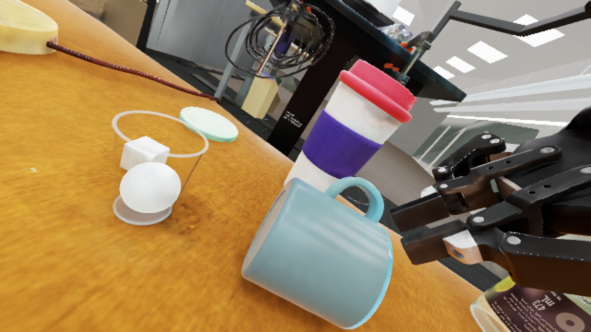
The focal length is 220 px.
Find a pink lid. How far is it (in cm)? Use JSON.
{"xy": [393, 101], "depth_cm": 21.6}
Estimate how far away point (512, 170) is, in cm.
14.0
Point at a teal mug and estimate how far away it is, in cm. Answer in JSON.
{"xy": [319, 242], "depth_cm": 13.1}
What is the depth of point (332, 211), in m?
0.147
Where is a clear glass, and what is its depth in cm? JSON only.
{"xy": [149, 176], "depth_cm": 12.9}
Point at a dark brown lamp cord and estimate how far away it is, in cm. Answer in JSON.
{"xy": [89, 58], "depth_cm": 26.9}
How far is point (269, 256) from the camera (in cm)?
12.7
